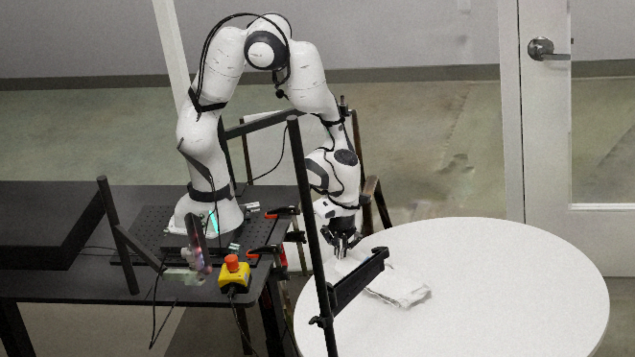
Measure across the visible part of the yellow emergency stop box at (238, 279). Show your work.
Real span ~ 10.2 cm
Endpoints: (217, 281), (252, 279)
Span in the image = sqrt((252 - 217)**2 + (281 - 279)**2) = 35 px
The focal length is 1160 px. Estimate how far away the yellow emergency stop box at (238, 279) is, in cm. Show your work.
Depth = focal length * real span / span in the image = 1160 * 10.2 / 35 = 338.1 cm
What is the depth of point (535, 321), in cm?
321.2
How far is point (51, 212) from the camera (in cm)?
352.0
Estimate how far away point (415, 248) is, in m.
3.56
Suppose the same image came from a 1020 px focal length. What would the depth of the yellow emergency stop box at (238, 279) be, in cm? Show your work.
Depth = focal length * real span / span in the image = 1020 * 10.2 / 35 = 297.3 cm
